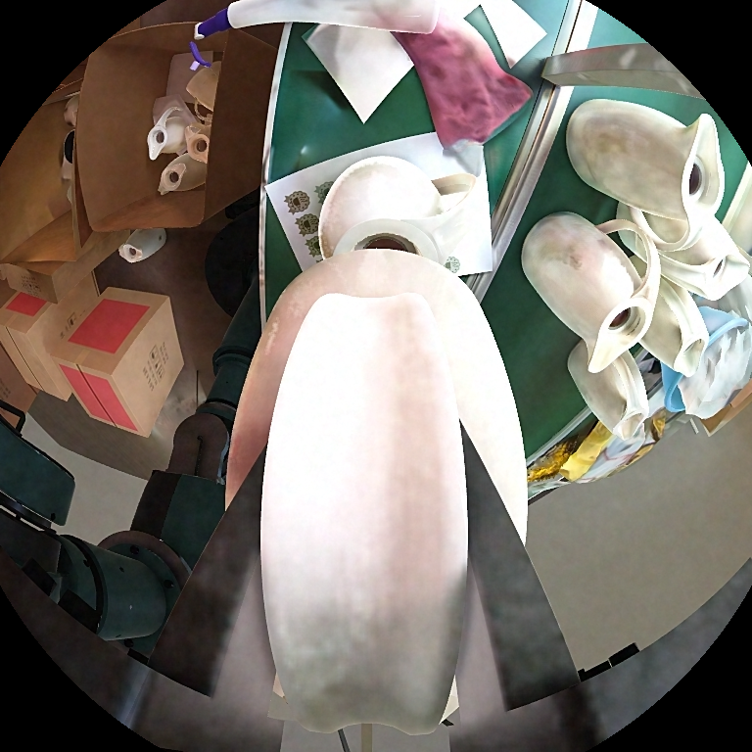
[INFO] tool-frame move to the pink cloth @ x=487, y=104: Right: 13.2 centimeters, then up: 26.1 centimeters, then forward: 26.9 centimeters
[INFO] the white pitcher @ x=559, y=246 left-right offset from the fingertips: Right: 23.8 centimeters
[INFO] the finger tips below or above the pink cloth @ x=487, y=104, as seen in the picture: Below
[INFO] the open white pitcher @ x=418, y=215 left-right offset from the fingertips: Right: 3.3 centimeters
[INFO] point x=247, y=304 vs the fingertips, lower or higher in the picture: Higher
